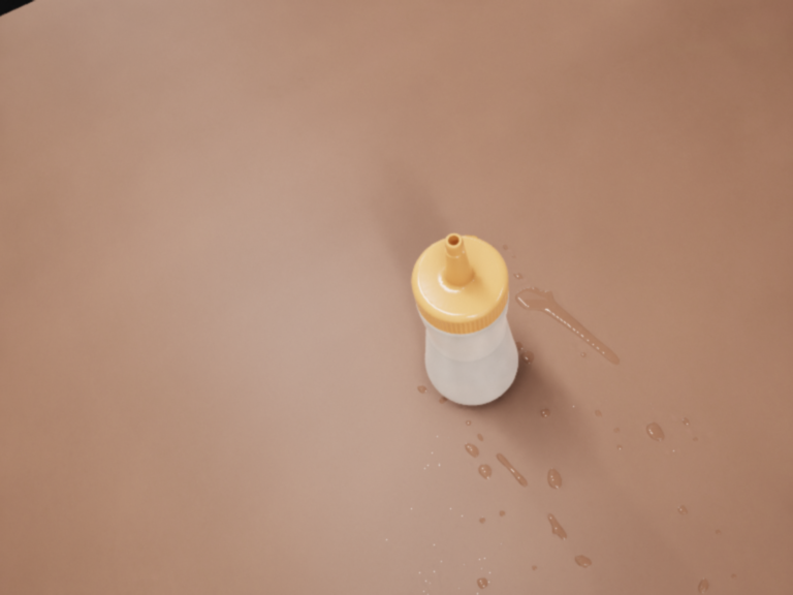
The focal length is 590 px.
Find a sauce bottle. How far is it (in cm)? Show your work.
Position in the image: (460, 376)
Edges: (425, 359), (516, 345)
Span in the image = √((516 - 425)² + (359 - 345)²) = 92 px
Actual span ≈ 6.5 cm
Depth = focal length · actual span / span in the image = 590 · 6.5 / 92 = 41.7 cm
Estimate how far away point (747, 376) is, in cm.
42.5
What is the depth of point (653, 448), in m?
0.416
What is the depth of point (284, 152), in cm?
57.6
